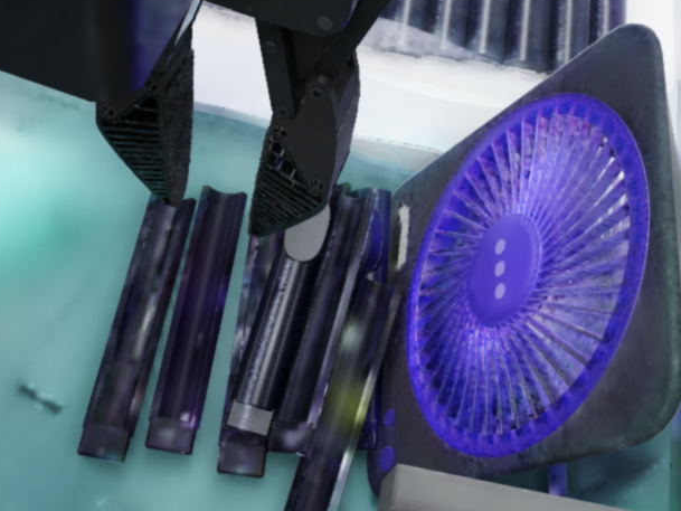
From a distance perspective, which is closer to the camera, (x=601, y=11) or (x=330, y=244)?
(x=330, y=244)

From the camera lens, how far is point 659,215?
305mm

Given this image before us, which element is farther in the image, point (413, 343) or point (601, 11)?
point (601, 11)

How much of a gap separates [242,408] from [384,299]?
8.1cm

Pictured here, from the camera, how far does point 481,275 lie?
0.377m

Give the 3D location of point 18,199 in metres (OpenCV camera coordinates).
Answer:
(-0.154, -0.027, 0.457)

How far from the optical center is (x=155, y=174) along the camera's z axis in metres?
0.359

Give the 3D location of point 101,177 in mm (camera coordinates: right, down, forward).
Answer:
(-117, -38, 468)

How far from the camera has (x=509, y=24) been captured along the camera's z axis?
0.533m

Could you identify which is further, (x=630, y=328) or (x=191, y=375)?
(x=191, y=375)

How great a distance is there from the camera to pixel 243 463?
1.337 ft

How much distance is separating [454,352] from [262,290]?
0.107 meters

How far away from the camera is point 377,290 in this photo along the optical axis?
43.9 centimetres

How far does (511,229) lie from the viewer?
1.205 feet

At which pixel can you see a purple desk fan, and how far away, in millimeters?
(593, 247), 328 millimeters

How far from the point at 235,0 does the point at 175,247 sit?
20.1cm

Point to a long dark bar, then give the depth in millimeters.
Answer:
[201,328], 435 millimeters

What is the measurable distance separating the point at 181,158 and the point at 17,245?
128 millimetres

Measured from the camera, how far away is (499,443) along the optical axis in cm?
34.4
